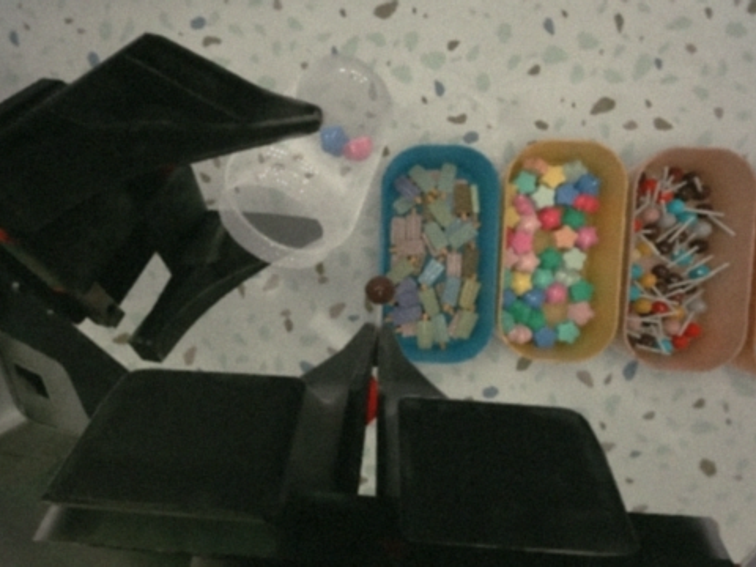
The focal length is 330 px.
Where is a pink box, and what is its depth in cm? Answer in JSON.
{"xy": [723, 345], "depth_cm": 29.3}
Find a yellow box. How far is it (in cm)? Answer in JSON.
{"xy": [599, 334], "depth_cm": 30.0}
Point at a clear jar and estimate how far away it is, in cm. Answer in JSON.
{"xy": [331, 181], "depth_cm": 15.5}
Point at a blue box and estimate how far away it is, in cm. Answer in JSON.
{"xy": [485, 185], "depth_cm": 30.9}
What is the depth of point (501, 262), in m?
0.29
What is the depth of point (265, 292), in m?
0.34
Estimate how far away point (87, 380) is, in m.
0.35
